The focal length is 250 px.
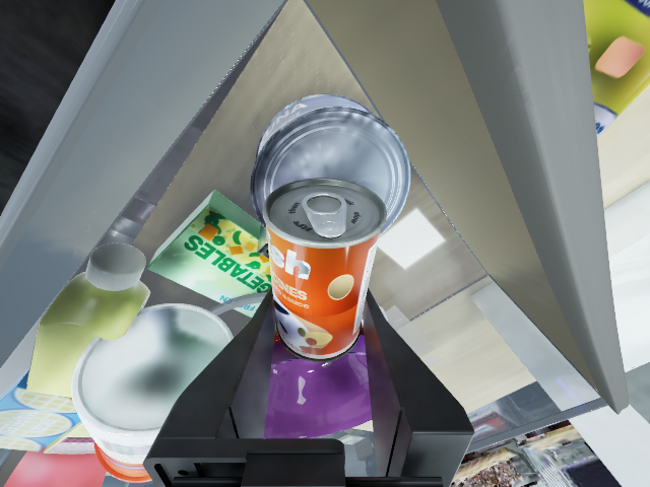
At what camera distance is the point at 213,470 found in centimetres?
8.2

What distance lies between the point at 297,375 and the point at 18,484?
0.300 meters

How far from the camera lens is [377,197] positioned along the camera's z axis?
118 millimetres

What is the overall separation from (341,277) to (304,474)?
62 mm

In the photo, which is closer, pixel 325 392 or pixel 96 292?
pixel 96 292

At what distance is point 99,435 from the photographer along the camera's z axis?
0.131 metres

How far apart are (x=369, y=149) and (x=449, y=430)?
0.381 feet

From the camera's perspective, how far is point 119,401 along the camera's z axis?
138mm

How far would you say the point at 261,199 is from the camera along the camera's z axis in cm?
13.4

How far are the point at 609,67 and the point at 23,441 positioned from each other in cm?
54.2

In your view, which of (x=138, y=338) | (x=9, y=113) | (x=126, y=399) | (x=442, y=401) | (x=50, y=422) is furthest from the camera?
(x=9, y=113)

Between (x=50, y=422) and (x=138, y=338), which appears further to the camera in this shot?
(x=50, y=422)

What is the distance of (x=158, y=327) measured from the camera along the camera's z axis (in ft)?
0.570

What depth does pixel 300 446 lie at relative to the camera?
0.077 metres

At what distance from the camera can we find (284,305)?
4.88 inches

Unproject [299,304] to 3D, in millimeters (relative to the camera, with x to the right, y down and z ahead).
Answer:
(-12, 28, 117)

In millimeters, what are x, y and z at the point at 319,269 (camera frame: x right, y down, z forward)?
(-2, 10, 100)
